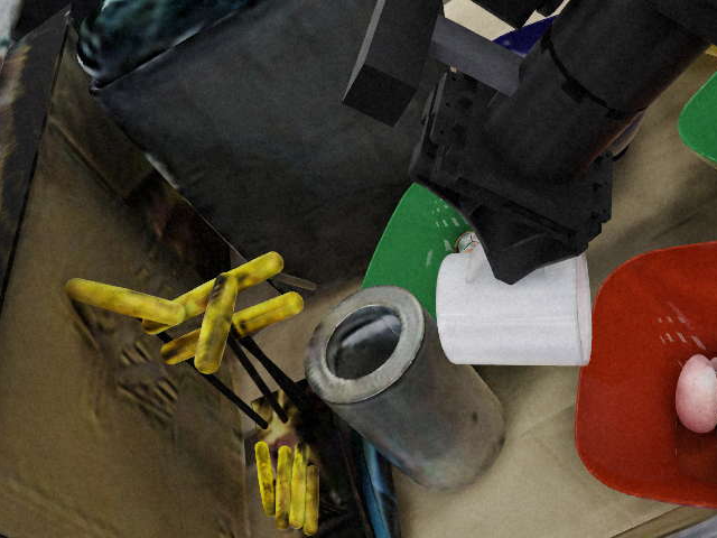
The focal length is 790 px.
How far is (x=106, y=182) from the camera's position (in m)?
0.821

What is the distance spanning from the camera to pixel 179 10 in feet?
2.341

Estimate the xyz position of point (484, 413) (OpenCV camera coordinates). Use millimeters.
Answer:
(100, 114, 624)

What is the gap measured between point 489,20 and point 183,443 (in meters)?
0.686

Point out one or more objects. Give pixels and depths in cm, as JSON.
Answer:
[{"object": "pink plush animal", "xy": [691, 385], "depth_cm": 55.8}, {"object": "silver metal cylinder", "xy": [362, 381], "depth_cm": 55.9}, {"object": "yellow rounded bar", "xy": [294, 303], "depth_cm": 60.7}]

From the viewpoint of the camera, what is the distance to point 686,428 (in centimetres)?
57.5

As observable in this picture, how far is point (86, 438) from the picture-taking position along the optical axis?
0.584 metres

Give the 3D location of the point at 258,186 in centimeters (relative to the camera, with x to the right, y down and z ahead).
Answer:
(-10.0, -8.3, 78.7)

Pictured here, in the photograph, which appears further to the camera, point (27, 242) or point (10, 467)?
point (27, 242)

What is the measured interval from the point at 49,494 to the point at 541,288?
0.348 meters

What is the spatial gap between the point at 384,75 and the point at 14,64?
28.94 inches

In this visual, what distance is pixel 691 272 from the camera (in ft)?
1.919

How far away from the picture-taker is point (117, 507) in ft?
1.892

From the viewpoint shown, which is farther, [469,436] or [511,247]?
[469,436]

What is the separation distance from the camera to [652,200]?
72.5 cm

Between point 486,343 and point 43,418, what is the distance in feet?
1.031

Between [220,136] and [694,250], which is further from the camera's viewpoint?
[220,136]

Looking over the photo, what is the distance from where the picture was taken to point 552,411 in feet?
2.116
